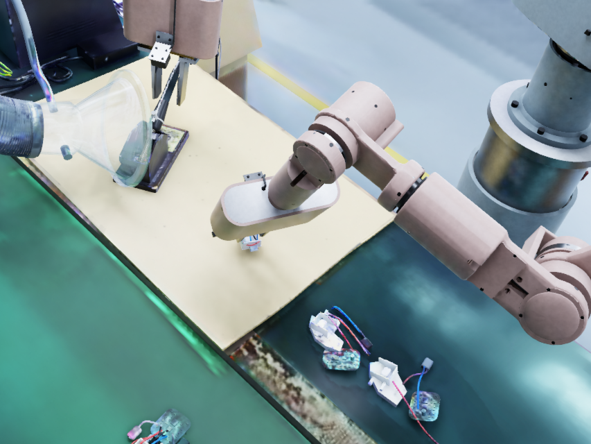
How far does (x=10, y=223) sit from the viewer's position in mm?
997

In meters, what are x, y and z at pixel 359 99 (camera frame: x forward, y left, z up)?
(0.673, -0.066, 0.125)

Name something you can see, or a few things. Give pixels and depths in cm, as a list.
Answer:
- circuit board assemblies (391, 386): 87.4 cm
- soldering iron stand (162, 159): 108.2 cm
- circuit board assembly (178, 422): 81.9 cm
- small black box (95, 55): 123.6 cm

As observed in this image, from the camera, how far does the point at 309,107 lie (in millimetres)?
2385

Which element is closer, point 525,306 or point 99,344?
point 525,306

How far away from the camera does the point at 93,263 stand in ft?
3.170

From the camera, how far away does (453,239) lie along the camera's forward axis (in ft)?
2.076

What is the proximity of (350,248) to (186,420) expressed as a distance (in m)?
0.364

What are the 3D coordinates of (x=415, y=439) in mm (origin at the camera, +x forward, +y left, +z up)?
(836, -152, -276)

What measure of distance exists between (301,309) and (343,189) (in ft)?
0.839

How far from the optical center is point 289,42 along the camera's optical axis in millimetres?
2647

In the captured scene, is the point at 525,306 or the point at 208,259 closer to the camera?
the point at 525,306

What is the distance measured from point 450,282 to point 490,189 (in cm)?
15.4

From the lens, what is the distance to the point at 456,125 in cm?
242.5

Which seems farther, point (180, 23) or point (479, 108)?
point (479, 108)

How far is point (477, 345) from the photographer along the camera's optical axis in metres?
0.942

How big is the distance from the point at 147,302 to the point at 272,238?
211 millimetres

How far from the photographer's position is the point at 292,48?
2.623 m
